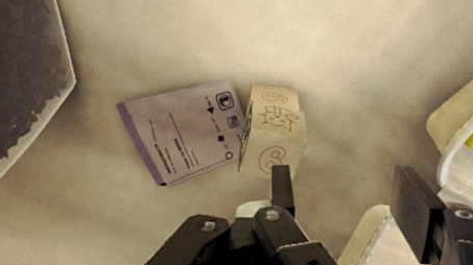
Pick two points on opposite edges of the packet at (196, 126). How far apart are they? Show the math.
Physical size ≈ 7.8 cm
Edge pixels: (136, 148), (242, 111)
Size in the image = √((242 - 136)² + (148 - 111)²) = 112 px
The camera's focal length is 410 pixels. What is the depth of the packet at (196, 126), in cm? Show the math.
Depth = focal length · physical size / size in the image = 410 · 7.8 / 112 = 28.6 cm
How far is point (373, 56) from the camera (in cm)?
24.8
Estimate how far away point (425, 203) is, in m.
0.136
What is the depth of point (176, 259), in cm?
10.2
